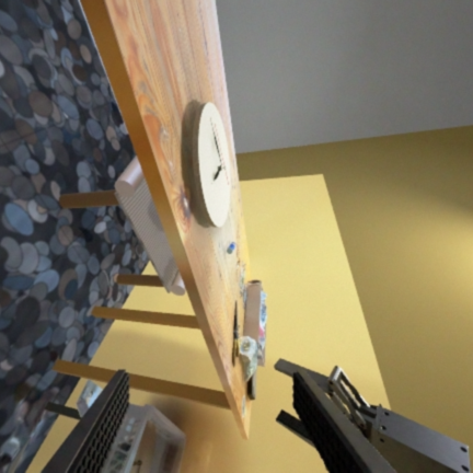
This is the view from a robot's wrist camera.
> I'd like the distance from the camera to point column 202, row 205. (Unit: mm) Return JSON.
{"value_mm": 362}
> Determine if point column 397, row 420 is positioned left of the end effector. Return JSON.
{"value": false}
> Question for the scene: gripper goes 60 millimeters ahead in its facing direction — is point column 419, row 436 still beyond it? Return JSON.
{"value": true}
> Is it a move to the right to line the TCP up with point column 419, row 436? Return JSON.
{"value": true}
> What depth would a depth sensor at the camera report for point column 397, row 420 (mm)? Return JSON.
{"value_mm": 297}
> Report point column 397, row 420's offset above or below the gripper's aim line in the gripper's own frame. (Unit: mm) Return JSON. Use signs: + is up.
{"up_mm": -134}
> How far must the end effector travel sideways and vertically to aim directly at point column 202, row 205 (mm)? Return JSON. Count right and up as positive.
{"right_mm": -5, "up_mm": 137}
